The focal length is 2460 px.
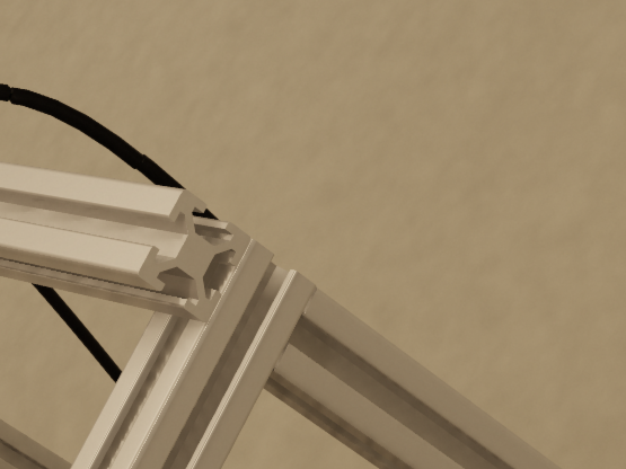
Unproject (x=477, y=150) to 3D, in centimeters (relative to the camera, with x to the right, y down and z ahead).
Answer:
(11.1, -5.7, 166.5)

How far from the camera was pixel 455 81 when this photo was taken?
172.3cm

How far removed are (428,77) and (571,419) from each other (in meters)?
0.365

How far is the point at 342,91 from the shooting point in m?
1.812

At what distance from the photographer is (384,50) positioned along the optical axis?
1.803 m

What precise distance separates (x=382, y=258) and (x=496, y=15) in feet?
0.648

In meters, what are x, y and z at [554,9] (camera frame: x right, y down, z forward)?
(0.166, -0.154, 1.688)

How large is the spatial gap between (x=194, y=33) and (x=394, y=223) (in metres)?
0.385

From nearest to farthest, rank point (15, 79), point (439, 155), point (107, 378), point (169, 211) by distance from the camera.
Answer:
point (169, 211), point (439, 155), point (107, 378), point (15, 79)

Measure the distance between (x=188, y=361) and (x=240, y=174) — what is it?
4.469ft

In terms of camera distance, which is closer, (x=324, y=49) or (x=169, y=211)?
(x=169, y=211)

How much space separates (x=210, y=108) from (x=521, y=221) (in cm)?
40.6

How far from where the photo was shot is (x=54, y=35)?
2168 millimetres

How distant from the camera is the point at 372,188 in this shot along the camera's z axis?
5.656ft

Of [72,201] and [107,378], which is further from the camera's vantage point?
[107,378]

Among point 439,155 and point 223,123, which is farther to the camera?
point 223,123

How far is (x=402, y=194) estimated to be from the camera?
1.697 meters

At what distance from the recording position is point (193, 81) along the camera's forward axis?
1.965m

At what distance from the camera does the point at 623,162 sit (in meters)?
1.556

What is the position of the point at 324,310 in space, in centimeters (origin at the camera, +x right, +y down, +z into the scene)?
(0.2, 1.6, 50.7)

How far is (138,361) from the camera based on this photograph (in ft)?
1.639

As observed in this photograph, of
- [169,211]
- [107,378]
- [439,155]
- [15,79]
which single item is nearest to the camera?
[169,211]

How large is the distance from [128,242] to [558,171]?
1.126m
